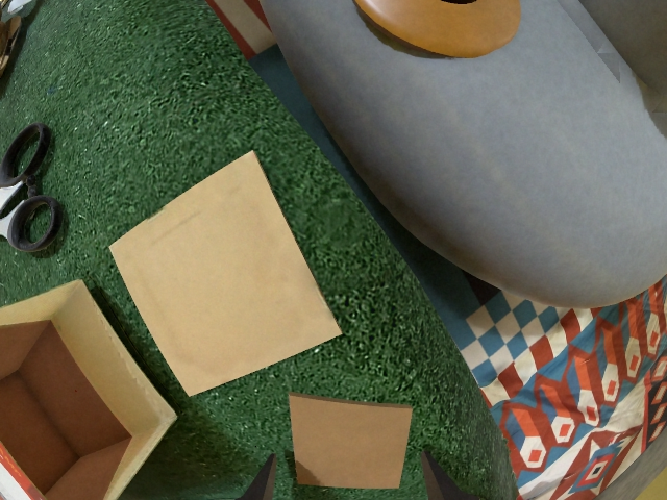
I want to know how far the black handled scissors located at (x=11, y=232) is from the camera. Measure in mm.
Close to 99 millimetres.
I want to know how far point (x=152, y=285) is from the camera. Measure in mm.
Close to 108 millimetres.
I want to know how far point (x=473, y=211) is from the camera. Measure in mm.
Close to 150 millimetres.
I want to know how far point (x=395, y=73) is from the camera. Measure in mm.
Close to 131 millimetres.
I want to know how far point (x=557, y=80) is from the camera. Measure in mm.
Close to 115 millimetres.
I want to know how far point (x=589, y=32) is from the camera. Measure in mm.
Close to 104 millimetres.
